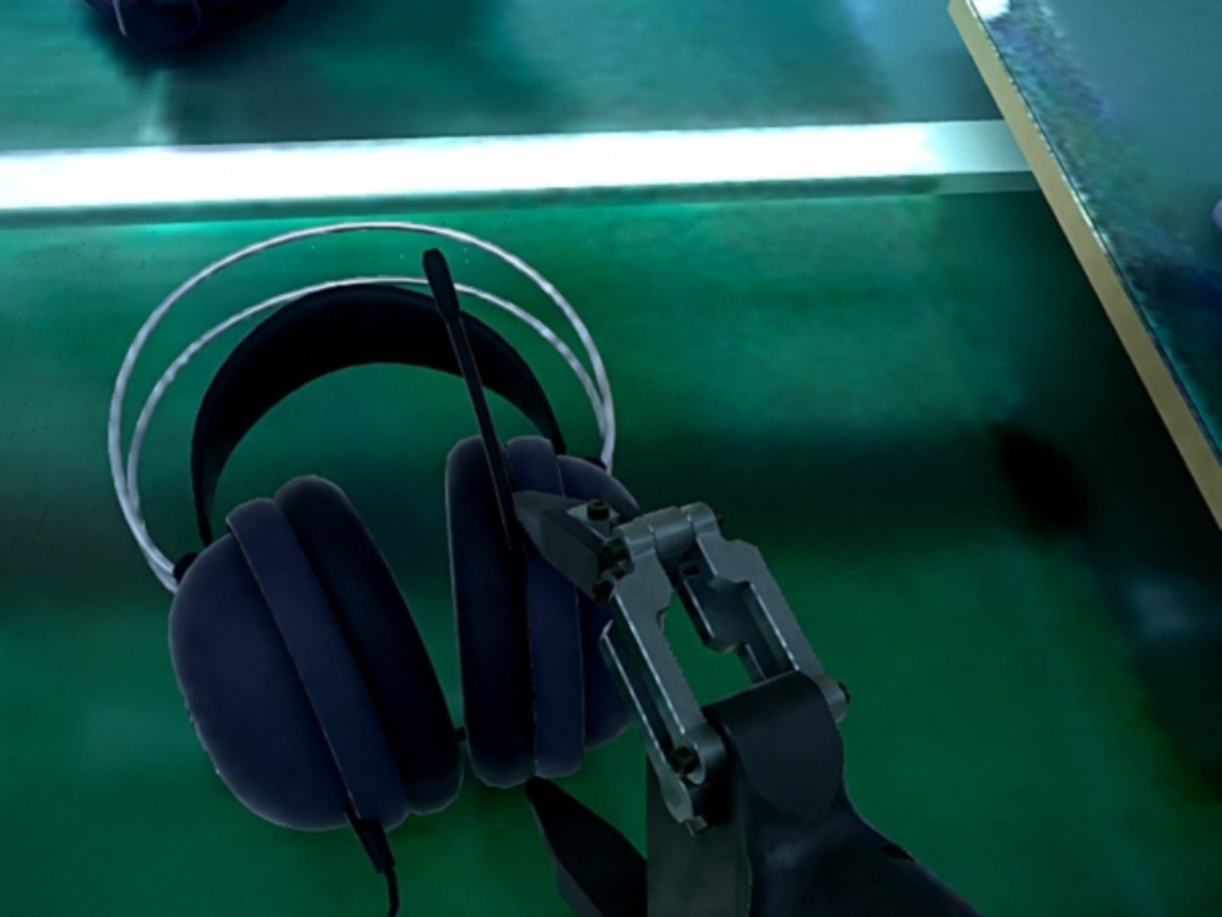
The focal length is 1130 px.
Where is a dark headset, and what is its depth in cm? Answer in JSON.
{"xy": [304, 699], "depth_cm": 28.3}
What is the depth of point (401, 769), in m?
0.29
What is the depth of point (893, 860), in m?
0.21
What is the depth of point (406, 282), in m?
0.44
